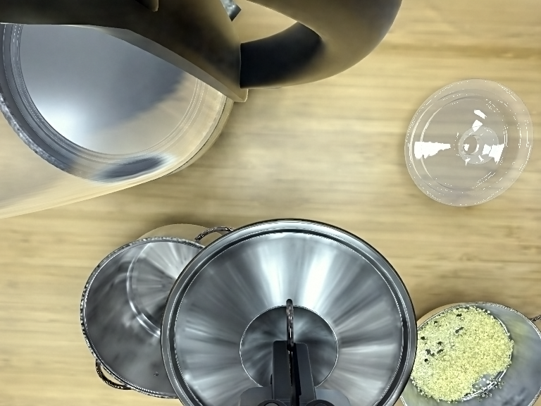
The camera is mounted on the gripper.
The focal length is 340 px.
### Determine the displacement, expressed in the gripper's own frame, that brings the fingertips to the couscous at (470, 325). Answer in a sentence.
The fingertips will meet the couscous at (470, 325) after a gripper-frame move of 15.9 cm to the right, 5.3 cm down and 12.2 cm forward.

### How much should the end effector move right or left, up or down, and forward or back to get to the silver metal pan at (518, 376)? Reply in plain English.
Looks like 20.1 cm to the right, 9.5 cm down and 11.6 cm forward.

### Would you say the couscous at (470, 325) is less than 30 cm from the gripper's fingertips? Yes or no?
yes

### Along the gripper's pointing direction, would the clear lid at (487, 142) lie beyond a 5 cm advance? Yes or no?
yes

